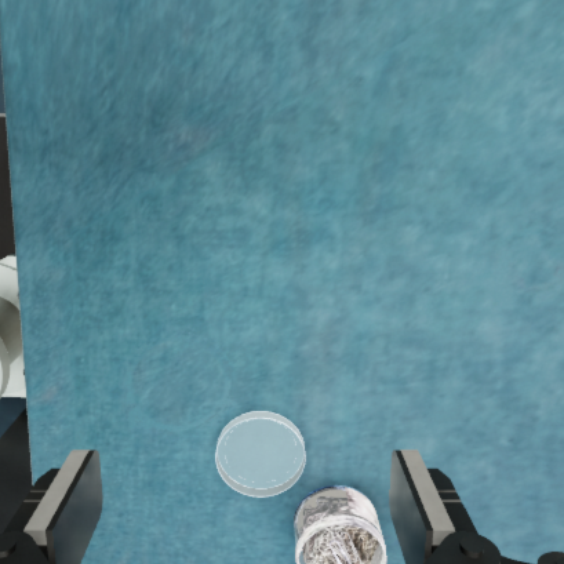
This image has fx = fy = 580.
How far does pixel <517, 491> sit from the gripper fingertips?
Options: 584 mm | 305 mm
305 mm

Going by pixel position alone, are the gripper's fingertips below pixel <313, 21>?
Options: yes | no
yes

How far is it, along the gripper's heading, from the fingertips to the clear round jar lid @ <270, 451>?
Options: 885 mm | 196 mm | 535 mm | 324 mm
196 mm

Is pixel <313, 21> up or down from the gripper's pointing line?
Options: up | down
up

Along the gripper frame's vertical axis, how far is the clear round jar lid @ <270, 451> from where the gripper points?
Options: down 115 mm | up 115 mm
down 115 mm

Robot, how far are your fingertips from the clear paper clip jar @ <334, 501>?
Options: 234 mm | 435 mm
234 mm

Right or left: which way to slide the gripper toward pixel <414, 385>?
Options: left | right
right

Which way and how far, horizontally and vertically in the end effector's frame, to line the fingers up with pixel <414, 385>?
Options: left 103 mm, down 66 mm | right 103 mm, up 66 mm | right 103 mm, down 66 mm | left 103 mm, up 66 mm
right 103 mm, down 66 mm

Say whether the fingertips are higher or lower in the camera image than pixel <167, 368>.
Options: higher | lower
lower

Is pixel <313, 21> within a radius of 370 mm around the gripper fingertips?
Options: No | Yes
Yes

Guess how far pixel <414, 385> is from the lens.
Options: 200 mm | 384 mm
384 mm

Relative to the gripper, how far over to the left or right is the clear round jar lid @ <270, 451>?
right 9 mm

